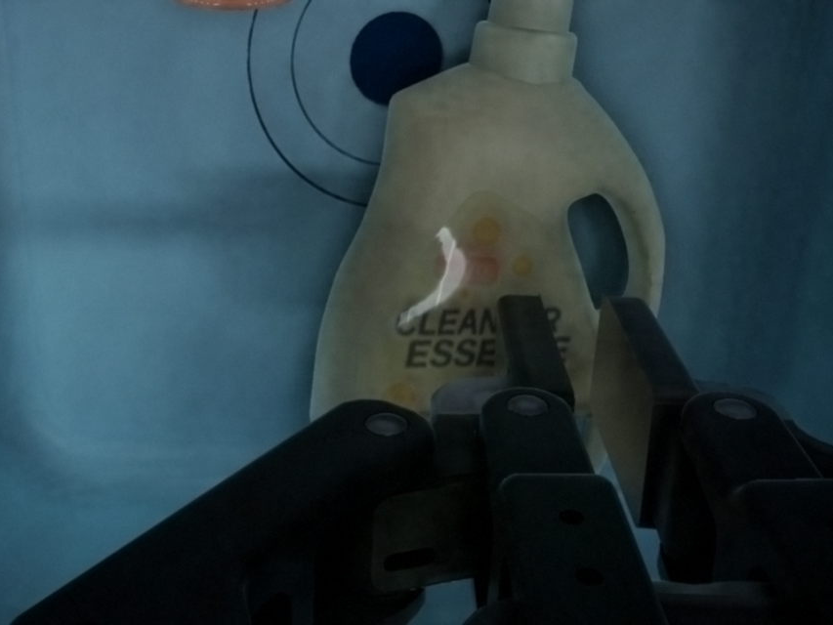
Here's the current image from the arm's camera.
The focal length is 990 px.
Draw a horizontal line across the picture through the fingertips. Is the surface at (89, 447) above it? No.
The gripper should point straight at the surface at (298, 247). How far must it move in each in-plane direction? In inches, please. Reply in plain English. 1.9 inches to the left and 0.1 inches up, then it's aligned.
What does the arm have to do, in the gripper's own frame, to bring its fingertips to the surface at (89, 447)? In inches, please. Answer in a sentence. The hand-frame displacement from the fingertips to the surface at (89, 447) is 3.7 inches to the left, 1.7 inches down and 1.3 inches forward.
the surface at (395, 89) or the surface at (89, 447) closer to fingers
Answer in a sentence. My pick is the surface at (395, 89).
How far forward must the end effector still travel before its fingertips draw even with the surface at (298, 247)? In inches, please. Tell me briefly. Approx. 1.4 inches.
